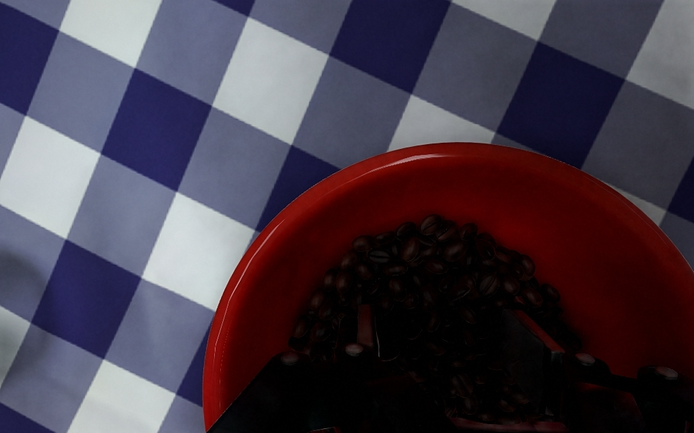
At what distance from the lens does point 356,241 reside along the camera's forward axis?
0.161m

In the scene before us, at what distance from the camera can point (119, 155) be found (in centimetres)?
18.5

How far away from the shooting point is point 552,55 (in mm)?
171

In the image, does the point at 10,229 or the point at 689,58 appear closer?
the point at 689,58

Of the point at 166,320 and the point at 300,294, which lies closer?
the point at 300,294

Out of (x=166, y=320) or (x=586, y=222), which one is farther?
(x=166, y=320)

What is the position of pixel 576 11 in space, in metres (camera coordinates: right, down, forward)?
(0.098, -0.088, 0.170)

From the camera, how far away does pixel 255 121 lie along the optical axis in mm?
180

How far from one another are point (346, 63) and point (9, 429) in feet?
0.778

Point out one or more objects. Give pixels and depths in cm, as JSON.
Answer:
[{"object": "coffee bean", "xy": [461, 378], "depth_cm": 16.2}]

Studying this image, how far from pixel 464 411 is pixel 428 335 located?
3.3cm

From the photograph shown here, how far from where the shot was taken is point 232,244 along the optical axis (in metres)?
0.183

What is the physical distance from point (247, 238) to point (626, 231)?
0.474 feet

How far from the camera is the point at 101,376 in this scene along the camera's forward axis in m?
0.189

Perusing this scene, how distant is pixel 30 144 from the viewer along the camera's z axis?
0.188 meters

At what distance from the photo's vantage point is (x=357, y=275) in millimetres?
167

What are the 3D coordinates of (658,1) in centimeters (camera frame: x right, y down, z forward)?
(13.1, -9.1, 16.8)

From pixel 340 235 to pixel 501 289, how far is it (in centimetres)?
7.1
